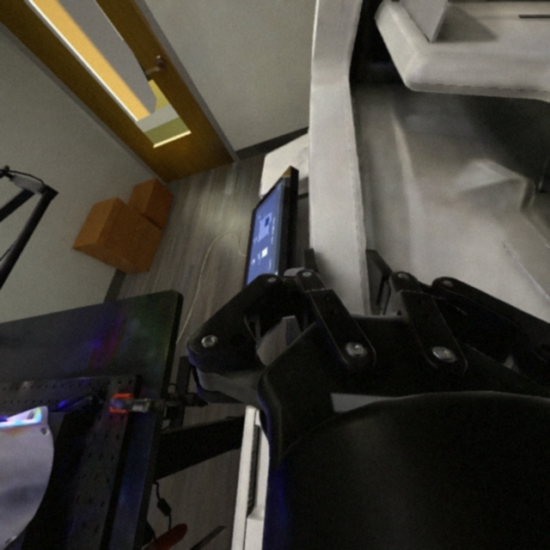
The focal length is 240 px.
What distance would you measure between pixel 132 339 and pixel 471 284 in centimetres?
50.7

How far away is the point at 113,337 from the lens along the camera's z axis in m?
0.47

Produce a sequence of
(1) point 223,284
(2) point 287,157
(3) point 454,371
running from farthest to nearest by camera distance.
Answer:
(1) point 223,284 > (2) point 287,157 > (3) point 454,371

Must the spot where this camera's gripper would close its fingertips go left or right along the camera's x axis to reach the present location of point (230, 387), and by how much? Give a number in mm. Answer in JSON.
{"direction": "left", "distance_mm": 59}

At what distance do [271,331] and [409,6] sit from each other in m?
0.27

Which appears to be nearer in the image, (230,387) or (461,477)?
(461,477)

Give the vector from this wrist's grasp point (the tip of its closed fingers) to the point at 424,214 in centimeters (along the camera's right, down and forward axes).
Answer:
(8.5, -4.3, 3.8)

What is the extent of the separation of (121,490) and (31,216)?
18.45 inches

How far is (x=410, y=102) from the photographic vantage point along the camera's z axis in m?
0.27

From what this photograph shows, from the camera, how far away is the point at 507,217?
19.7 cm

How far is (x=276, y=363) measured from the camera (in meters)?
0.08

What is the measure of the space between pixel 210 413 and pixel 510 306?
5.291ft

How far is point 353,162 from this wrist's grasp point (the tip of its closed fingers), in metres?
0.09

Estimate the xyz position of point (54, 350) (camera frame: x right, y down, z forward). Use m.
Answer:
(-0.489, 0.167, 0.528)

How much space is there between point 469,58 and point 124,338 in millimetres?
573

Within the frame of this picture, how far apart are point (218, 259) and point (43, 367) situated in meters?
1.44

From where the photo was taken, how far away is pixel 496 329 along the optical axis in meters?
0.09

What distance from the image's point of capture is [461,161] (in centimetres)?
23.6

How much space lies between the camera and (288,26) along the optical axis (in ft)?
4.81

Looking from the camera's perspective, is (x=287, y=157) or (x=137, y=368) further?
(x=287, y=157)

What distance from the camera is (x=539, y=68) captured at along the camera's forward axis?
137mm

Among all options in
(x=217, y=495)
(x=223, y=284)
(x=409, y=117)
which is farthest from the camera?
(x=223, y=284)

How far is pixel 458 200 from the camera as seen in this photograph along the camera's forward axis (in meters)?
0.21

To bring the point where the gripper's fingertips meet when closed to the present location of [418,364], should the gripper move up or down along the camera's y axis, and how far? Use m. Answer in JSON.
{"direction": "down", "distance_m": 0.037}

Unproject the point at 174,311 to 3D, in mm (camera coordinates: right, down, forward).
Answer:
(-185, 67, 436)

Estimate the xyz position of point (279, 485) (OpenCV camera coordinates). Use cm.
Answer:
(0.1, 3.9, 4.4)

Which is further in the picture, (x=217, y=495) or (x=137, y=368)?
(x=217, y=495)
